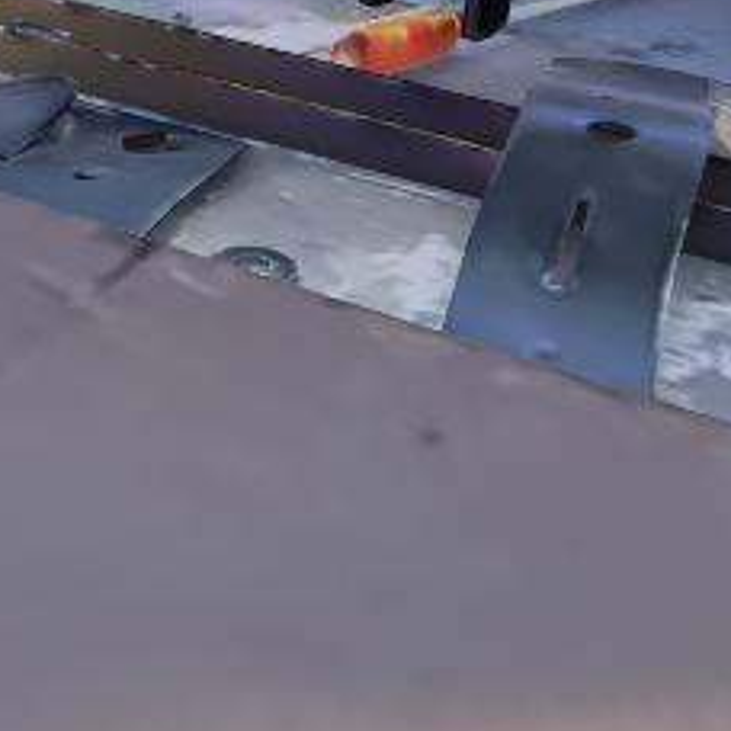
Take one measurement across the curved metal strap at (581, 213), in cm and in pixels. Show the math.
Real size ≈ 7.6 cm
Opposite edges: (486, 192), (682, 237)
Apparent size = √((682 − 486)² + (237 − 192)²) = 201 px
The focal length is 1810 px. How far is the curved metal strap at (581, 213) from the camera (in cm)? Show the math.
Distance from the camera = focal length × real size ÷ apparent size = 1810 × 7.6 ÷ 201 = 68.4 cm
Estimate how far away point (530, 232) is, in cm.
69.2
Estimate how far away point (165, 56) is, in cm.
87.3
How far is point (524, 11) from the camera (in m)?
0.95
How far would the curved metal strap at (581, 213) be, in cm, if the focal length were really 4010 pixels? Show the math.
Distance from the camera = focal length × real size ÷ apparent size = 4010 × 7.6 ÷ 201 = 151.6 cm
